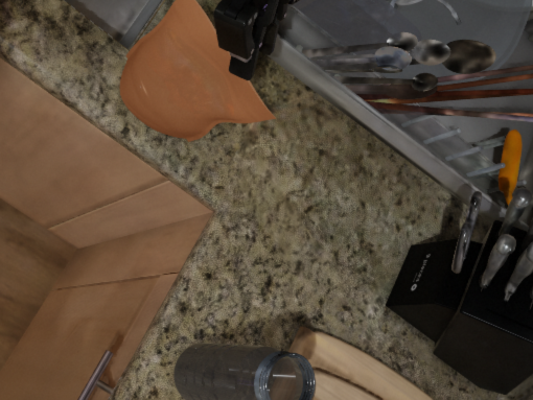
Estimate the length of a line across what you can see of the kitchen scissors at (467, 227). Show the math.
Actual span ~ 9.6 cm
Edges: (455, 272), (478, 191)
Span in the image = sqrt((478 - 455)**2 + (272 - 191)**2) = 84 px
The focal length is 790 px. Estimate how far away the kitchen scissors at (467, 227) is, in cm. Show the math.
Distance from the camera = focal length * actual span / span in the image = 790 * 9.6 / 84 = 90.3 cm
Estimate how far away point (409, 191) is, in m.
1.089
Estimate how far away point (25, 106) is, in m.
1.078
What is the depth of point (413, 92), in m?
0.930
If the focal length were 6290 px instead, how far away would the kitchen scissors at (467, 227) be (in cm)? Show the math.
Distance from the camera = focal length * actual span / span in the image = 6290 * 9.6 / 84 = 718.9 cm
